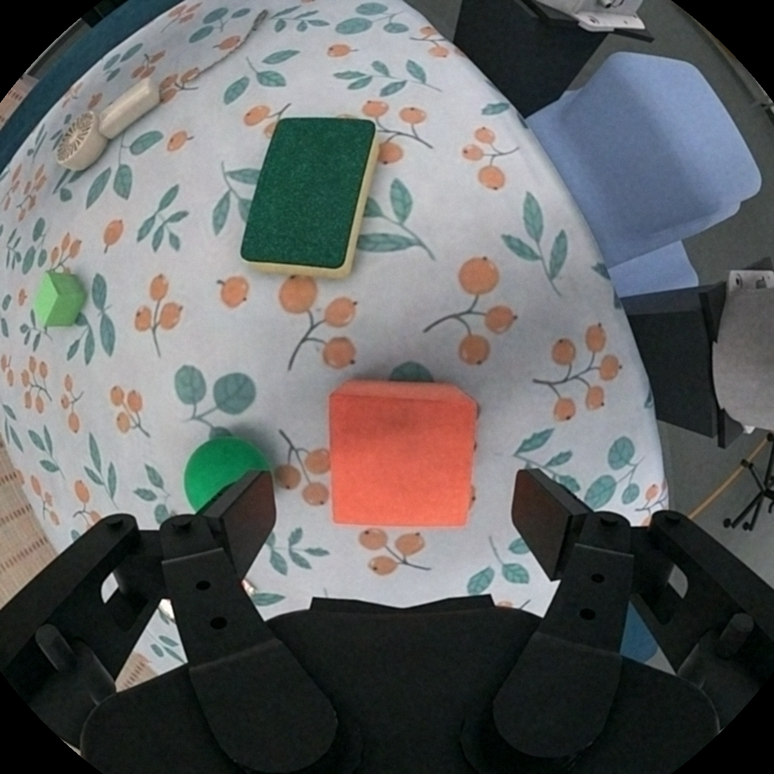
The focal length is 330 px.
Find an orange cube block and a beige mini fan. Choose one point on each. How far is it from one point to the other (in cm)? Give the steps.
Orange cube block: pixel (392, 476), depth ≈ 15.8 cm
Beige mini fan: pixel (149, 99), depth ≈ 16.8 cm
Gap across the image ≈ 39.0 cm
Depth gap = 16.8 − 15.8 = 1.0 cm
Straight-line distance = √(gap across the image² + depth gap²) = √(39.0² + 1.0²) = 39.0 cm
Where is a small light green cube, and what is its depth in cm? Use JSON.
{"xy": [57, 291], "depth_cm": 17.2}
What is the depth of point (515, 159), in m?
0.197
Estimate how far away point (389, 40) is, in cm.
17.8
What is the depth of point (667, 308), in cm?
27.0
